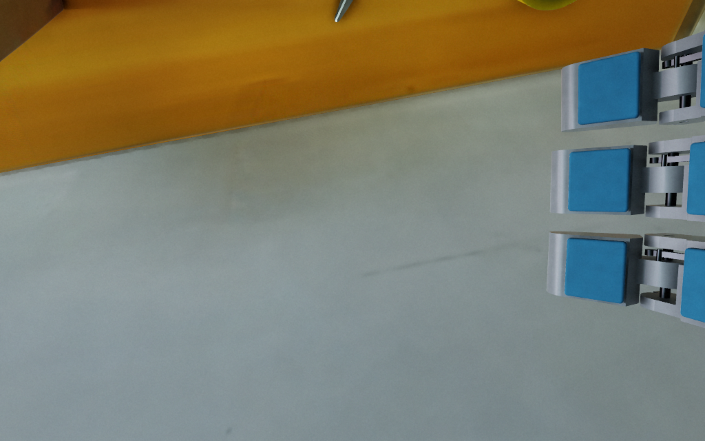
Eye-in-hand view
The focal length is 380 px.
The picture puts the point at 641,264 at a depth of 134 mm.
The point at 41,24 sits 302 mm from the camera.
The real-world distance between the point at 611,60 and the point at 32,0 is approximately 388 mm.
